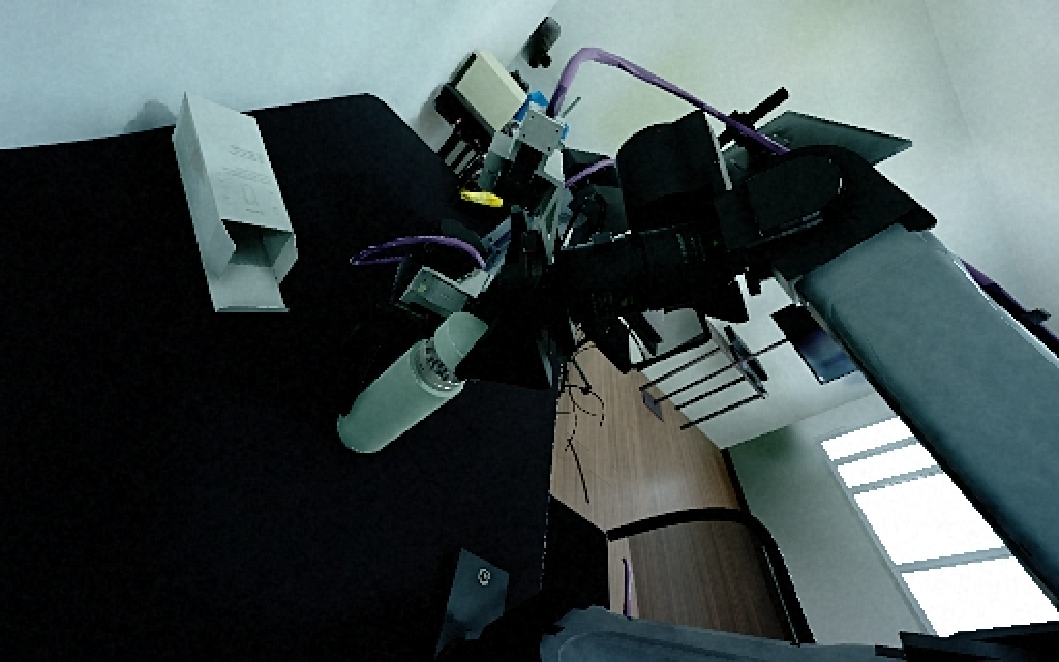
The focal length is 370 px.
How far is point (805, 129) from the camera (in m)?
0.978
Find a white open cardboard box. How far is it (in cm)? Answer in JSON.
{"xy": [234, 203], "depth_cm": 36.7}
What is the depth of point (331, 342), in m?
0.440
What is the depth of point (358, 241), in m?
0.563
